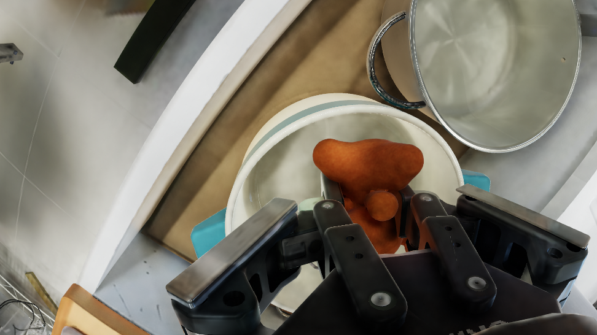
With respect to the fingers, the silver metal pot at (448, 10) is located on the right.
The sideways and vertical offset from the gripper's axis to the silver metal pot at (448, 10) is 6.6 cm to the right and 9.9 cm up.
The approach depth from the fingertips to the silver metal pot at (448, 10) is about 4.3 cm.
